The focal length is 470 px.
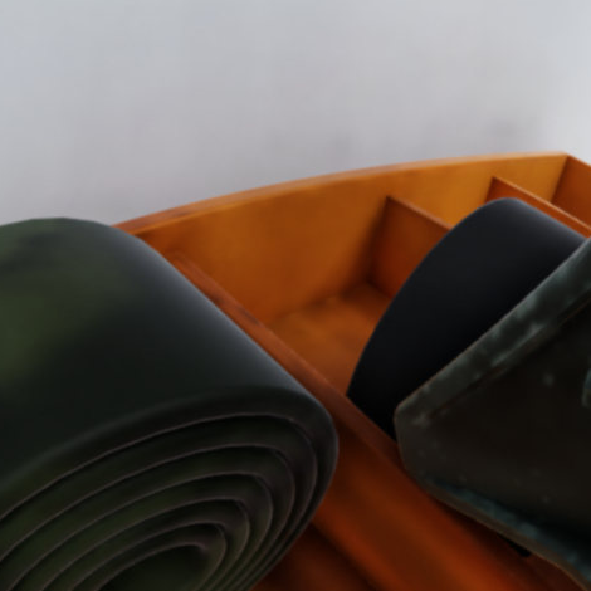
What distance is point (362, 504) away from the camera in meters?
0.073

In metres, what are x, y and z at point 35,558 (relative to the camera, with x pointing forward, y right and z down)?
(0.031, -0.023, 0.022)

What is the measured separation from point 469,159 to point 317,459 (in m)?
0.157

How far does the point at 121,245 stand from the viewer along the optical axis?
6.1 centimetres

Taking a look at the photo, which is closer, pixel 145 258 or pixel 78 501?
pixel 78 501

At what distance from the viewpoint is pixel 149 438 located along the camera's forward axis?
1.41 inches

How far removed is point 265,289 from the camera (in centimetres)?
13.6

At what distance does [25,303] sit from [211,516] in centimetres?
3.1

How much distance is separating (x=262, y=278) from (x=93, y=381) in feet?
0.325

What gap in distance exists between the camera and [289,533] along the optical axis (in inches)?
2.69

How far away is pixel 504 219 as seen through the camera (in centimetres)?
7.4

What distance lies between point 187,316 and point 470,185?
0.167m

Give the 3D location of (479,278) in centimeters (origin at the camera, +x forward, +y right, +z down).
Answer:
(6.8, 2.8, -0.3)

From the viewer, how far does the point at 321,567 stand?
0.082 m

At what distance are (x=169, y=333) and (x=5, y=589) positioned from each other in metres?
0.029

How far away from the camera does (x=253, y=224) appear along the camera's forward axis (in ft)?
0.393

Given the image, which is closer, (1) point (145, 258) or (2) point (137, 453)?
(2) point (137, 453)

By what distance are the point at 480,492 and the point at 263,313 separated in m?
0.096

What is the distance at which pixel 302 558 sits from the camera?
0.084m

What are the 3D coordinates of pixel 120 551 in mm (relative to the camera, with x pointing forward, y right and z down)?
(39, -18, 25)

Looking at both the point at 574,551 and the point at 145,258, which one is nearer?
the point at 574,551
